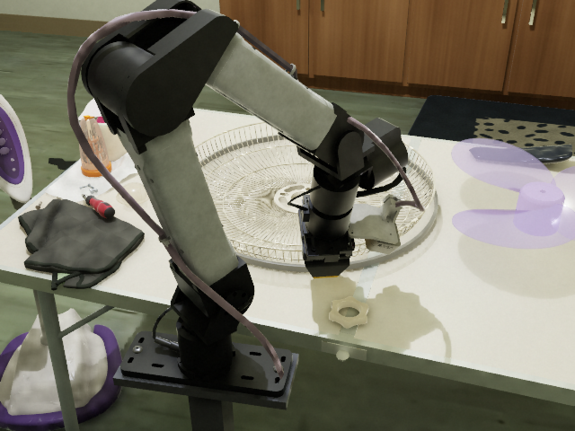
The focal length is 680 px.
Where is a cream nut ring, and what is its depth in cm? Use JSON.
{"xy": [349, 321], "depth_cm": 89.7}
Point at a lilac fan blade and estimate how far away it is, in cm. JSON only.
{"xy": [533, 226], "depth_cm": 99.0}
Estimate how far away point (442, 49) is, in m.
2.713
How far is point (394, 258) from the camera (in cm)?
103.1
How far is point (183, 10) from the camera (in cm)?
64.2
